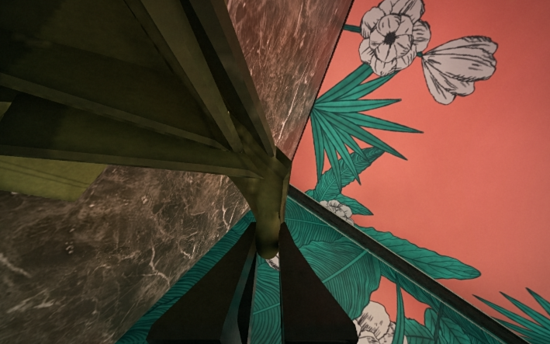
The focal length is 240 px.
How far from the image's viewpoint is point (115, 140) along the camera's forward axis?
0.264 ft

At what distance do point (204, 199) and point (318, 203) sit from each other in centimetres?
48.7

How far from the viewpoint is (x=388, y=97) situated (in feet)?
1.731

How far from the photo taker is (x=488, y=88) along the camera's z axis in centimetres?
42.6

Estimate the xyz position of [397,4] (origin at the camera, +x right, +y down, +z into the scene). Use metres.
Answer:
(0.227, -0.309, 0.439)

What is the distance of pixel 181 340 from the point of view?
0.223 feet

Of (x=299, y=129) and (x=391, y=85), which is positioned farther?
(x=299, y=129)

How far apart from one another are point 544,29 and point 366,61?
0.269m

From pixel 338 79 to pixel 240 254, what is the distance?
0.554m

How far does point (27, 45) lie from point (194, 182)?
285mm

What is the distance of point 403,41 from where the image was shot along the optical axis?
1.515 feet

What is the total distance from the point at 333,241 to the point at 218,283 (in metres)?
0.734

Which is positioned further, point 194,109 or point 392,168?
point 392,168

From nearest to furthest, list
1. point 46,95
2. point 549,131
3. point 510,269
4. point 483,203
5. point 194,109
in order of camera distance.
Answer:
point 46,95 < point 194,109 < point 549,131 < point 483,203 < point 510,269

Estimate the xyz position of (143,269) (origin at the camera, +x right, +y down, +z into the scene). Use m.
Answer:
(-0.200, 0.149, 0.375)

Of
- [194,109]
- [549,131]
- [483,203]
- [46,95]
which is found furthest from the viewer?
[483,203]

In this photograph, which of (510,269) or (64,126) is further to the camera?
(510,269)

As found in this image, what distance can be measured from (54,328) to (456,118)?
705mm

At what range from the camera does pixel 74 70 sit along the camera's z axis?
0.273 feet

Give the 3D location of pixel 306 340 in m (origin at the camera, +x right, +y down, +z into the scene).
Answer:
(0.009, 0.046, 0.066)

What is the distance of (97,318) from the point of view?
0.344 m

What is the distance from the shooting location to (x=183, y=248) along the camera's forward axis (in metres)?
0.454

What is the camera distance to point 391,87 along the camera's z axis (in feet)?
1.687
